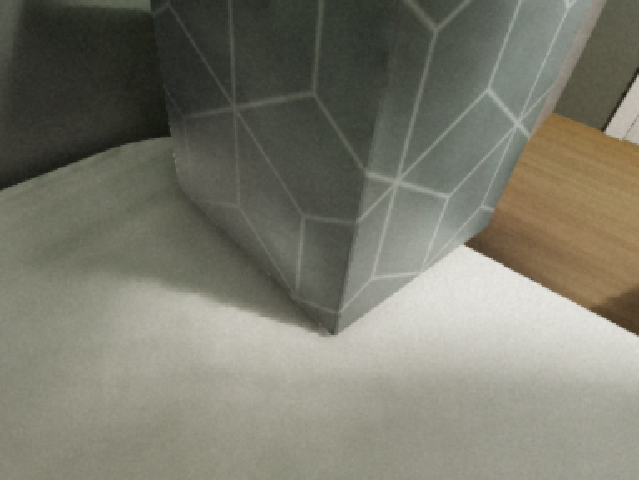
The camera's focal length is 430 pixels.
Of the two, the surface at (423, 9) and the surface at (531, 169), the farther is the surface at (531, 169).
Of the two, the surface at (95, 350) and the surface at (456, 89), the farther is the surface at (95, 350).
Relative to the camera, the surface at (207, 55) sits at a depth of 15 cm.
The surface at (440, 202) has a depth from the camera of 16 cm.
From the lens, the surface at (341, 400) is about 15 cm away.
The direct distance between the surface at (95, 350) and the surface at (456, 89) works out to 15 cm.
